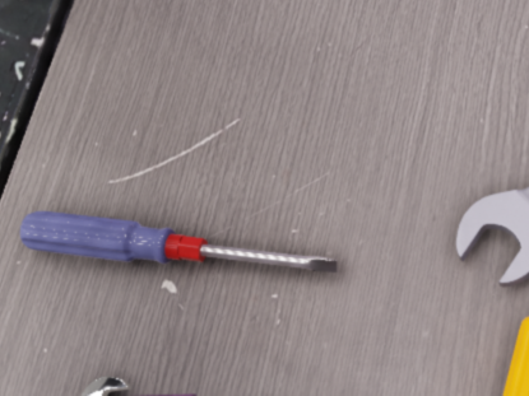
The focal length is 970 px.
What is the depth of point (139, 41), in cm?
57.2
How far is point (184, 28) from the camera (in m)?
0.57
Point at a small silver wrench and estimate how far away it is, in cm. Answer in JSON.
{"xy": [96, 386], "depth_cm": 48.6}
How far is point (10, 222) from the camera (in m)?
0.54
